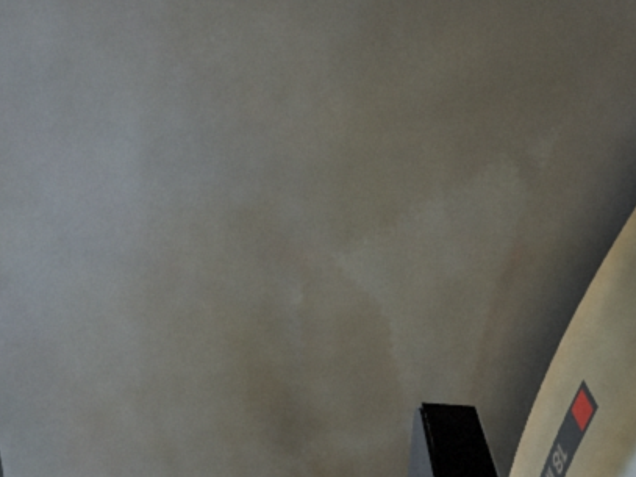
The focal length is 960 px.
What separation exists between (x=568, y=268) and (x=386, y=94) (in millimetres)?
48

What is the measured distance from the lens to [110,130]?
0.155 metres

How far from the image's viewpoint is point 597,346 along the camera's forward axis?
0.515ft

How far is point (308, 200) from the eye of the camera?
163mm

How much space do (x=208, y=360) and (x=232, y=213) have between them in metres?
0.032

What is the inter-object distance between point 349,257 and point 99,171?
0.046 metres

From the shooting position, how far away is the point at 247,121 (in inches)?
6.10

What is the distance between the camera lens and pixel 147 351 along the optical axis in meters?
0.178

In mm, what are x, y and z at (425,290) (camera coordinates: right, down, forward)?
(19, 9, 174)

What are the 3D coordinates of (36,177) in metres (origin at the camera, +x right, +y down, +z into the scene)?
(-0.047, -0.010, 0.158)

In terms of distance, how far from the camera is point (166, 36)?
0.147 meters

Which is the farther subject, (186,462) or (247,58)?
(186,462)

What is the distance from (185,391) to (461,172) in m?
0.068

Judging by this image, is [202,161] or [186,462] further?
[186,462]

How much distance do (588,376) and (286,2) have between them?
0.252ft

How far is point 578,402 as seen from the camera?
6.29 inches

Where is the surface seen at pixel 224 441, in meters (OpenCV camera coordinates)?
(-0.019, 0.041, 0.191)

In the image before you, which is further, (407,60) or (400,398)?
(400,398)

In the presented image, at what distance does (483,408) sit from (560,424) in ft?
0.084

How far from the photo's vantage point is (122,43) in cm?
14.7

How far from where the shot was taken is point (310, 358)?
0.181 metres
